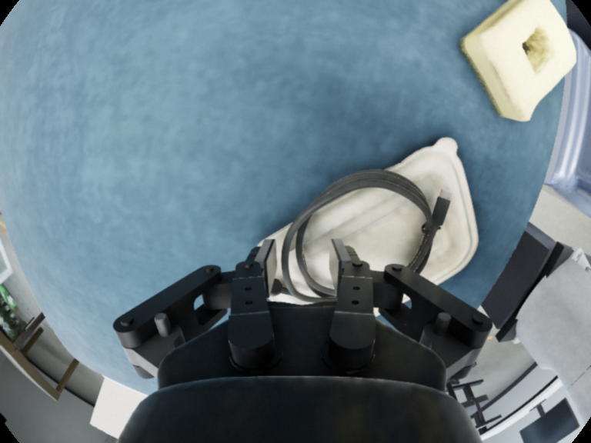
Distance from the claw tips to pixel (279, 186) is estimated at 5.1 cm.
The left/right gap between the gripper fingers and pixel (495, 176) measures 16.5 cm to the right.
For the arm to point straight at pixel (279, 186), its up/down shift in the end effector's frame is 4.1 cm up.
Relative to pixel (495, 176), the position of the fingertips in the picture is lower.
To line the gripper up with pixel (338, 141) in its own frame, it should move 2.3 cm to the right and 7.2 cm up.
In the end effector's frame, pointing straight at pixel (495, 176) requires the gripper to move up.
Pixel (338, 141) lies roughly 7.8 cm from the fingertips.
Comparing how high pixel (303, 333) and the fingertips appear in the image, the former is lower.
